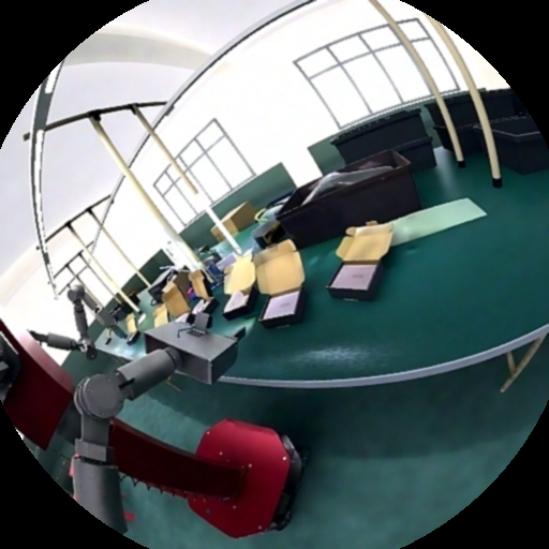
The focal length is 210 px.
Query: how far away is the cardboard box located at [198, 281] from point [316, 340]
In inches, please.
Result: 22.8 inches
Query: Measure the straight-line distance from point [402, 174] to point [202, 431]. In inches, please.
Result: 71.3 inches
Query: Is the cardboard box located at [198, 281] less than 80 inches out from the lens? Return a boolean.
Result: true
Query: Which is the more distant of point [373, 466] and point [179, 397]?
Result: point [179, 397]
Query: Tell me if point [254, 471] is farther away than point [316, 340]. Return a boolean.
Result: true
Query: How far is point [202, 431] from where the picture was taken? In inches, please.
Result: 45.3 inches
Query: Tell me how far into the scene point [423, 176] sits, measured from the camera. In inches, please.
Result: 25.0 inches
